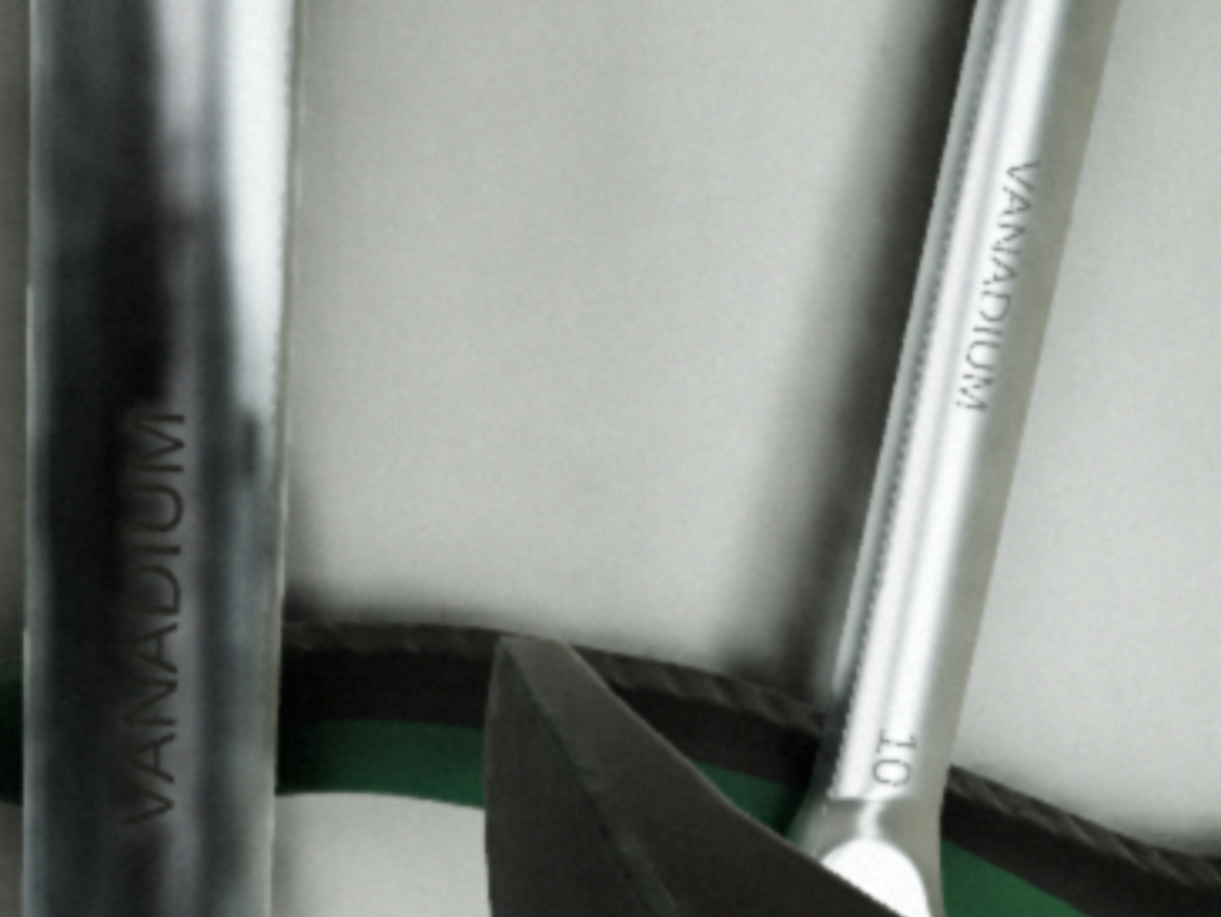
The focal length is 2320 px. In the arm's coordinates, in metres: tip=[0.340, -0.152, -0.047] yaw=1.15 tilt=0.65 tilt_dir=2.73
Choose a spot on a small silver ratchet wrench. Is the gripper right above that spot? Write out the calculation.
Small silver ratchet wrench: at (991, 232)
Spot straight below the gripper: (104, 486)
Offset right in the picture ≈ 0.064 m
Offset up in the picture ≈ 0.019 m
Picture right, in the arm's axes = (cos(yaw), sin(yaw)) = (cos(1.15), sin(1.15)) = (0.408, 0.913)
Picture up, in the arm's axes = (-sin(yaw), cos(yaw)) = (-0.913, 0.408)
Move = offset right * picture right + offset up * picture up = 0.064 * (0.408, 0.913) + 0.019 * (-0.913, 0.408) = (0.009, 0.066) m
New position = tip + move = (0.340, -0.152) + (0.009, 0.066) = (0.349, -0.086) m
Distance to move = sqrt(0.009^2 + 0.066^2) = 0.067 m
Lined up (within 0.02 m)? 0.067 >= 0.02, so no
